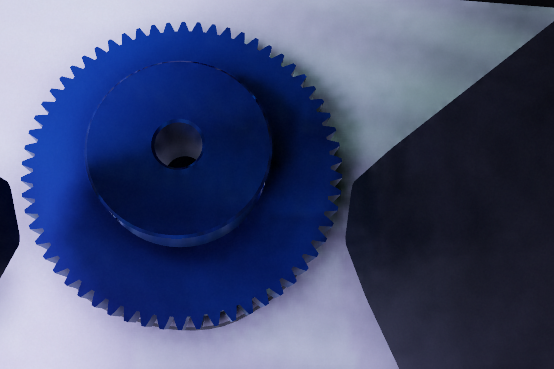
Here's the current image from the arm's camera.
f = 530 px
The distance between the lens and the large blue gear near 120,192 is 9 centimeters.
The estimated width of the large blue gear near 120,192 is 6 centimeters.
